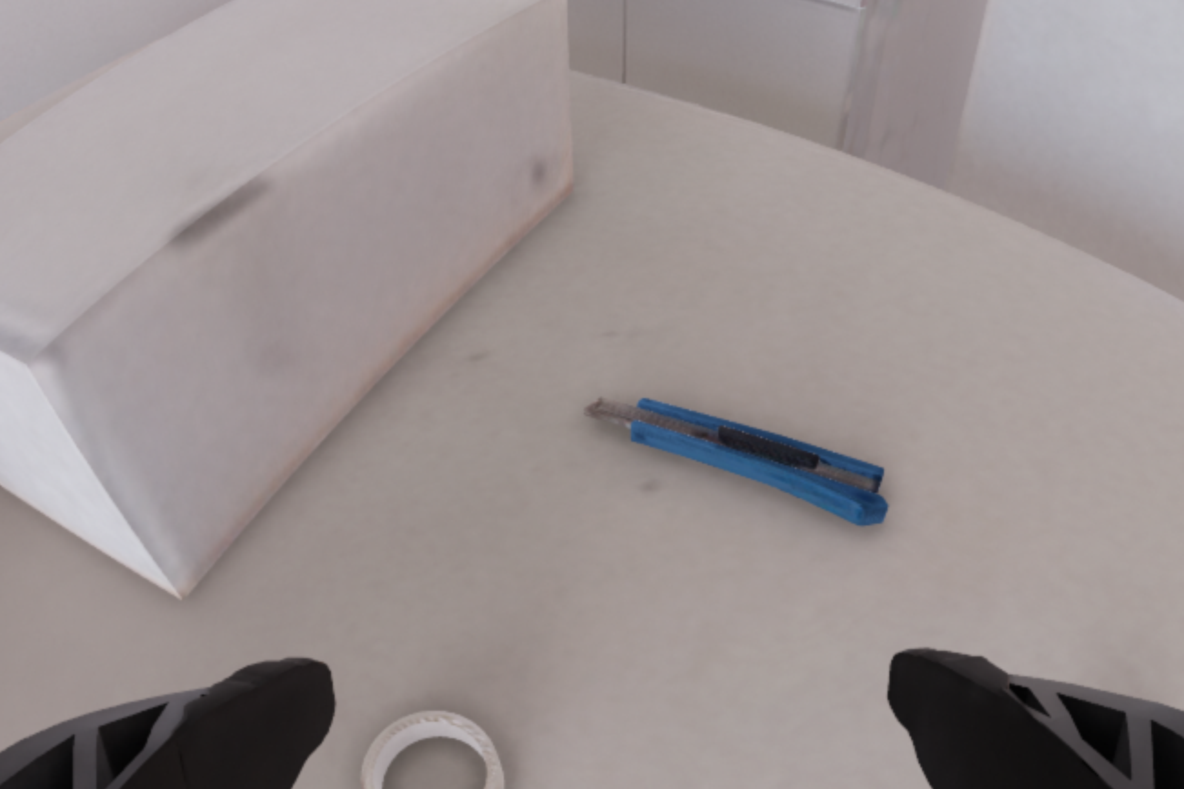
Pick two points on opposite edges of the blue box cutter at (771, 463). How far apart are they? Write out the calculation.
Physical span: about 13.1 cm
Opposite edges: (591, 403), (887, 502)
Apparent span = sqrt((887 - 591)^2 + (502 - 403)^2) = 312 px
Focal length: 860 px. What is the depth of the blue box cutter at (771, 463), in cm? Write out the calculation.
Depth = focal length * physical span / apparent span = 860 * 13.1 / 312 = 36.1 cm
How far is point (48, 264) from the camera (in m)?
0.245
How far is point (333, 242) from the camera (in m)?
0.323
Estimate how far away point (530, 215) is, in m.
0.465
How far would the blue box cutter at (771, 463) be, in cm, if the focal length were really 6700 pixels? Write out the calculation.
Depth = focal length * physical span / apparent span = 6700 * 13.1 / 312 = 281.3 cm
